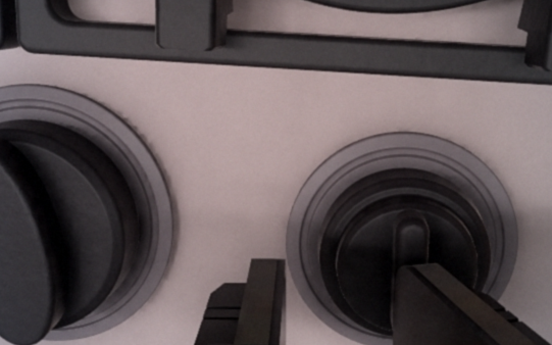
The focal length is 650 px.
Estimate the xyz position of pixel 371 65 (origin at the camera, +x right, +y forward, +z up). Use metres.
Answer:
(0.019, 0.131, 0.021)

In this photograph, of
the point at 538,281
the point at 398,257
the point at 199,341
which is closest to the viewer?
the point at 199,341

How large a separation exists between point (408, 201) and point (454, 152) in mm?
19

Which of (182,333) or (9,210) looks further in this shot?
(182,333)

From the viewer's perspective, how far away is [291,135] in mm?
148

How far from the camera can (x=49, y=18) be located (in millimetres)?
135

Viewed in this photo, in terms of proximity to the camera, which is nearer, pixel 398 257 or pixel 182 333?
pixel 398 257

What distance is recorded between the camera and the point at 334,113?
0.146 m

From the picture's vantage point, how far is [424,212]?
0.434ft

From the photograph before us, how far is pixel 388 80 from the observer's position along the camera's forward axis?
0.143 meters

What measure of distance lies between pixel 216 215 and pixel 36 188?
4.0 centimetres

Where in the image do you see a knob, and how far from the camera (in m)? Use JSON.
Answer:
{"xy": [67, 176], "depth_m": 0.139}

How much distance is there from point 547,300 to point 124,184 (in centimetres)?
10.2

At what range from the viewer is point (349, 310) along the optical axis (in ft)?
0.472

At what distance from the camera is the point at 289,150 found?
14.9cm

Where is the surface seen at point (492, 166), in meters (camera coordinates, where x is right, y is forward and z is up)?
(0.048, 0.146, 0.001)

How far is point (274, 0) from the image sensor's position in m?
0.141

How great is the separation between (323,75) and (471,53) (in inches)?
1.26
